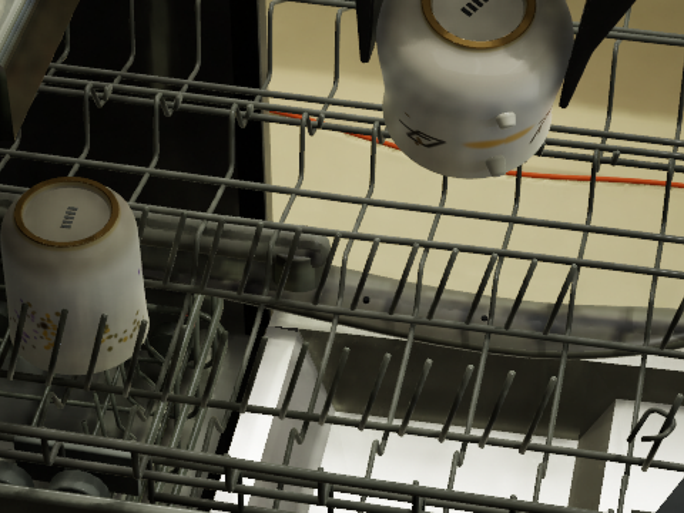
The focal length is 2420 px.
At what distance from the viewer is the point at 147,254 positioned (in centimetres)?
119.6

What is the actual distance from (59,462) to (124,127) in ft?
1.894

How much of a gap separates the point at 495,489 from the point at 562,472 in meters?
0.045

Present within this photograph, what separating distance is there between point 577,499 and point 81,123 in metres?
0.386

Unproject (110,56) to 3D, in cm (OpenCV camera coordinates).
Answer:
(-14.0, -12.1, 146.5)

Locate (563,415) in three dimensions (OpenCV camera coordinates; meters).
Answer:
(0.141, 0.101, 1.541)

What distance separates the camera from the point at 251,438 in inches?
59.10

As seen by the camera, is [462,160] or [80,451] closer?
[462,160]

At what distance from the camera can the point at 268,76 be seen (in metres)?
1.278

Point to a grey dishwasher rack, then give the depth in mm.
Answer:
[365, 301], 1170 mm

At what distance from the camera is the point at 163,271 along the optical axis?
3.900 ft

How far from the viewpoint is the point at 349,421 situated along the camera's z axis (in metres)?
1.080

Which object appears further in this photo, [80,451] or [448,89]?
[80,451]

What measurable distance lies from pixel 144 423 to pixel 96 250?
1.733 ft

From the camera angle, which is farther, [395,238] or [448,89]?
[395,238]

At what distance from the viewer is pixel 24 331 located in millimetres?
1098

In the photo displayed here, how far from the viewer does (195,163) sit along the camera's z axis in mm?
1510

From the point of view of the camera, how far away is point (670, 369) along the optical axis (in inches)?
60.33
